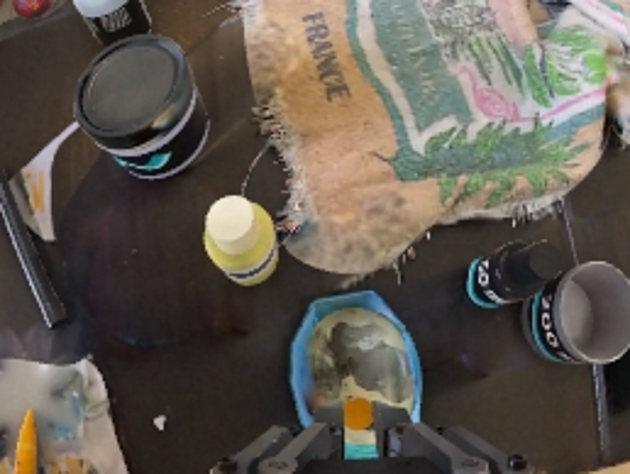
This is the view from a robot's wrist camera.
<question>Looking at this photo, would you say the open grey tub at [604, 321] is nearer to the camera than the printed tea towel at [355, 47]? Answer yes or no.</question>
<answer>Yes</answer>
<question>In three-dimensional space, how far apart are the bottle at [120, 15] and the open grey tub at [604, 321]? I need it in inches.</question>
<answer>16.0 inches</answer>
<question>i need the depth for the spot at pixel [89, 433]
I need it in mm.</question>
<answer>262 millimetres</answer>
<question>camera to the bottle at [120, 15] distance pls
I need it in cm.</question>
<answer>29.7 centimetres</answer>
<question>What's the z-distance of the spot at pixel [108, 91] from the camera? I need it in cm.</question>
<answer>24.6 centimetres</answer>
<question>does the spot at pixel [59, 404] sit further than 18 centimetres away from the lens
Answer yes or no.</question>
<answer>Yes</answer>
